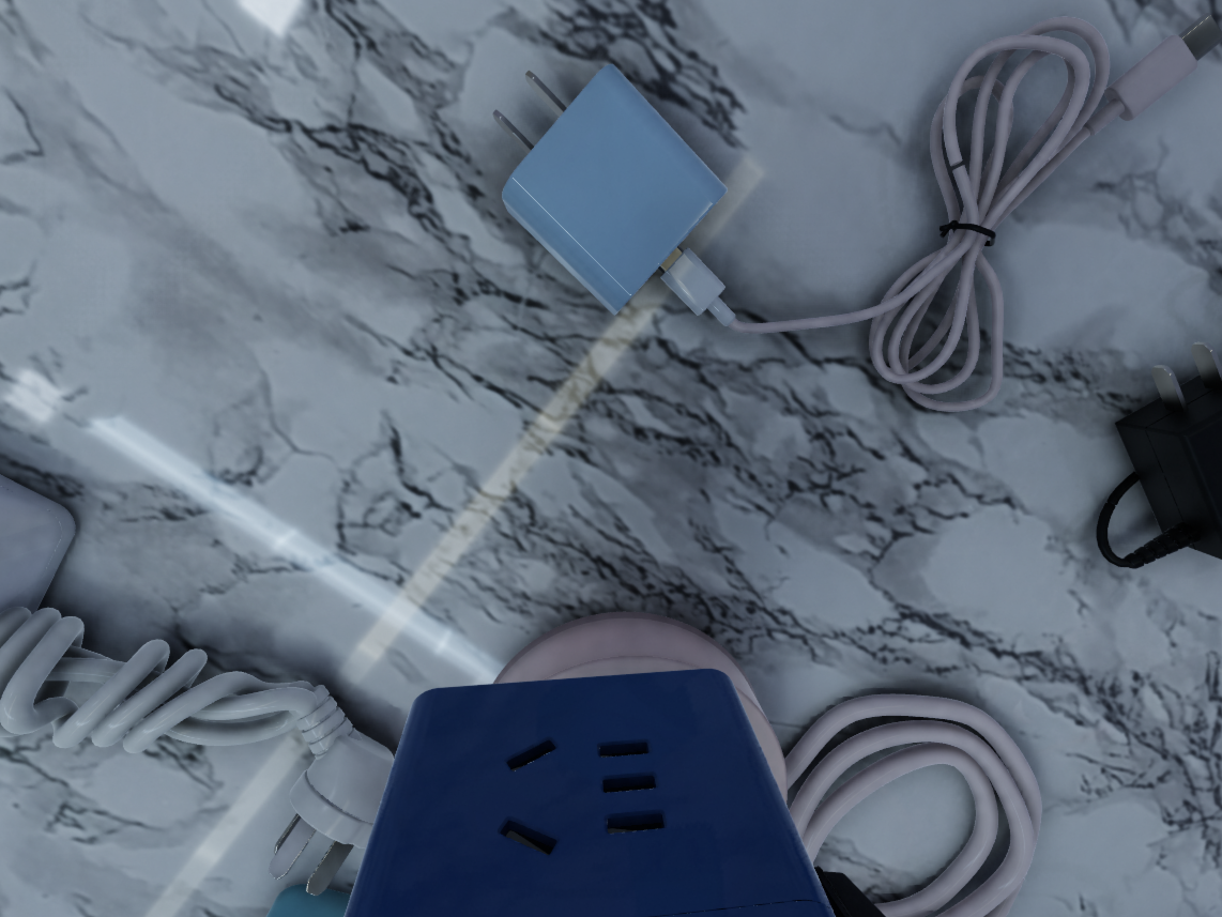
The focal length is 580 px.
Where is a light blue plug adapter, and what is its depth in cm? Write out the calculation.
Position in the image: (587, 196)
Edges: (531, 234), (653, 109)
Size in the image = √((653 - 531)² + (234 - 109)²) = 175 px
Physical size ≈ 4.2 cm
Depth = focal length × physical size / size in the image = 580 × 4.2 / 175 = 13.9 cm
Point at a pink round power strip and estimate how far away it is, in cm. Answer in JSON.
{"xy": [627, 632], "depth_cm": 18.2}
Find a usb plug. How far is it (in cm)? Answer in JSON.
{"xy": [685, 285], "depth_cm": 16.0}
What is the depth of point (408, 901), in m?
0.068
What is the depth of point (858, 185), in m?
0.174
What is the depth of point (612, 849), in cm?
7.4
